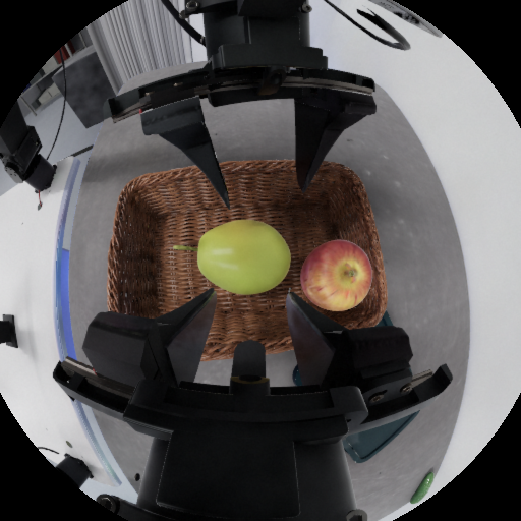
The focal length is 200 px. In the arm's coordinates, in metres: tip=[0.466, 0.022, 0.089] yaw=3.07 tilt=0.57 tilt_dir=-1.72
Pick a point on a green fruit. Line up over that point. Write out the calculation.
Green fruit: pixel (224, 264)
Spot straight below the gripper: (247, 298)
Error right in the image ≈ -0.022 m
Error up in the image ≈ 0.026 m
Image right, in the arm's axes = (cos(yaw), sin(yaw)) = (cos(3.07), sin(3.07)) = (-0.997, 0.072)
Image up, in the arm's axes = (-sin(yaw), cos(yaw)) = (-0.072, -0.997)
Move = error right × image right + error up × image up = -0.022 × (-0.997, 0.072) + 0.026 × (-0.072, -0.997) = (0.020, -0.028) m
Target = tip + move = (0.466, 0.022) + (0.020, -0.028) = (0.486, -0.006) m
Distance to move = √(0.020² + (-0.028)²) = 0.034 m
Lined up already (within 0.02 m)? 0.034 ≥ 0.02, so no
